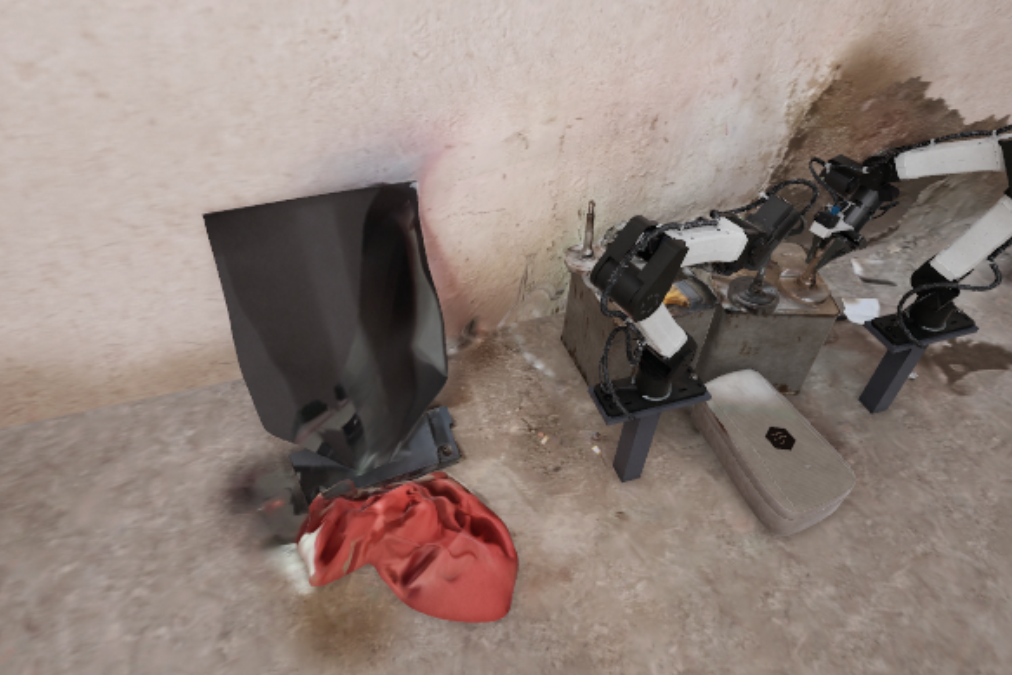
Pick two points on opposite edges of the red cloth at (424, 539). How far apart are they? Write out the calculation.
True span ≈ 41.2 cm
Edges: (309, 510), (518, 564)
Span in pixels = √((518 − 309)² + (564 − 510)²) = 216 px
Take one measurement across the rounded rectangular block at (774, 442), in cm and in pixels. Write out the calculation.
True span ≈ 20.1 cm
Edges: (731, 482), (803, 417)
Span in pixels = √((803 − 731)² + (482 − 417)²) = 97 px
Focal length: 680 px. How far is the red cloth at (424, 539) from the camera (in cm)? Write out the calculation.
Depth = focal length × true span ÷ span in pixels = 680 × 41.2 ÷ 216 = 129.7 cm
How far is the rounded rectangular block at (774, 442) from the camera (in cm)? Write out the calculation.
Depth = focal length × true span ÷ span in pixels = 680 × 20.1 ÷ 97 = 140.9 cm
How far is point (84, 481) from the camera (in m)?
1.394
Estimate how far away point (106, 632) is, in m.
1.168
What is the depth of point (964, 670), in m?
1.121
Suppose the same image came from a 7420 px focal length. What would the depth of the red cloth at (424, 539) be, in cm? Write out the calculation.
Depth = focal length × true span ÷ span in pixels = 7420 × 41.2 ÷ 216 = 1415.3 cm
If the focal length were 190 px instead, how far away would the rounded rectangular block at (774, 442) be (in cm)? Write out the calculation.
Depth = focal length × true span ÷ span in pixels = 190 × 20.1 ÷ 97 = 39.4 cm
